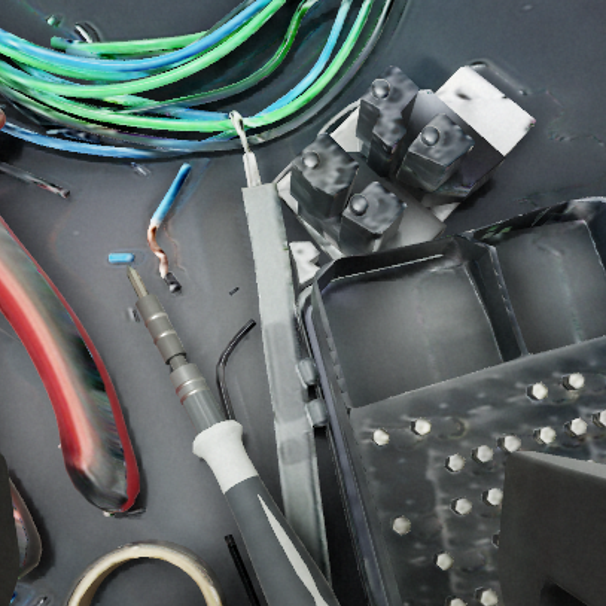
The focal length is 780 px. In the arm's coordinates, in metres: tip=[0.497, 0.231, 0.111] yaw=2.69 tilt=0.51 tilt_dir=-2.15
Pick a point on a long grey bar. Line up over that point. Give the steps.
Long grey bar: pixel (297, 505)
Spot straight below the gripper: (258, 500)
Gap right in the image ≈ 0.011 m
Gap up in the image ≈ -0.001 m
Image right, in the arm's axes = (cos(yaw), sin(yaw)) = (cos(2.69), sin(2.69)) = (-0.900, 0.436)
Image up, in the arm's axes = (-sin(yaw), cos(yaw)) = (-0.436, -0.900)
Move = gap right × image right + gap up × image up = 0.011 × (-0.900, 0.436) + (-0.001) × (-0.436, -0.900) = (-0.009, 0.006) m
Goal = tip + move = (0.497, 0.231) + (-0.009, 0.006) = (0.488, 0.237) m
Distance to move = √((-0.009)² + 0.006²) = 0.011 m
Lined up already (within 0.02 m)? 0.011 < 0.02, so yes
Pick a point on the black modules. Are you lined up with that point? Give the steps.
Black modules: pixel (361, 177)
Spot straight below the gripper: (258, 500)
Gap right in the image ≈ 0.030 m
Gap up in the image ≈ 0.097 m
Image right, in the arm's axes = (cos(yaw), sin(yaw)) = (cos(2.69), sin(2.69)) = (-0.900, 0.436)
Image up, in the arm's axes = (-sin(yaw), cos(yaw)) = (-0.436, -0.900)
Move = gap right × image right + gap up × image up = 0.030 × (-0.900, 0.436) + 0.097 × (-0.436, -0.900) = (-0.069, -0.074) m
Goal = tip + move = (0.497, 0.231) + (-0.069, -0.074) = (0.428, 0.157) m
Distance to move = √((-0.069)² + (-0.074)²) = 0.101 m
Lined up (within 0.02 m)? 0.101 ≥ 0.02, so no
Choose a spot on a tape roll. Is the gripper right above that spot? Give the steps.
Tape roll: pixel (93, 575)
Spot straight below the gripper: (258, 500)
Gap right in the image ≈ -0.045 m
Gap up in the image ≈ -0.020 m
Image right, in the arm's axes = (cos(yaw), sin(yaw)) = (cos(2.69), sin(2.69)) = (-0.900, 0.436)
Image up, in the arm's axes = (-sin(yaw), cos(yaw)) = (-0.436, -0.900)
Move = gap right × image right + gap up × image up = -0.045 × (-0.900, 0.436) + (-0.020) × (-0.436, -0.900) = (0.049, -0.002) m
Goal = tip + move = (0.497, 0.231) + (0.049, -0.002) = (0.546, 0.229) m
Distance to move = √(0.049² + (-0.002)²) = 0.049 m
Lined up (within 0.02 m)? 0.049 ≥ 0.02, so no
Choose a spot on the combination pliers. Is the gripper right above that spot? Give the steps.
Combination pliers: pixel (29, 301)
Spot straight below the gripper: (258, 500)
Gap right in the image ≈ -0.066 m
Gap up in the image ≈ 0.055 m
Image right, in the arm's axes = (cos(yaw), sin(yaw)) = (cos(2.69), sin(2.69)) = (-0.900, 0.436)
Image up, in the arm's axes = (-sin(yaw), cos(yaw)) = (-0.436, -0.900)
Move = gap right × image right + gap up × image up = -0.066 × (-0.900, 0.436) + 0.055 × (-0.436, -0.900) = (0.035, -0.078) m
Goal = tip + move = (0.497, 0.231) + (0.035, -0.078) = (0.532, 0.153) m
Distance to move = √(0.035² + (-0.078)²) = 0.085 m
Lined up (within 0.02 m)? 0.085 ≥ 0.02, so no
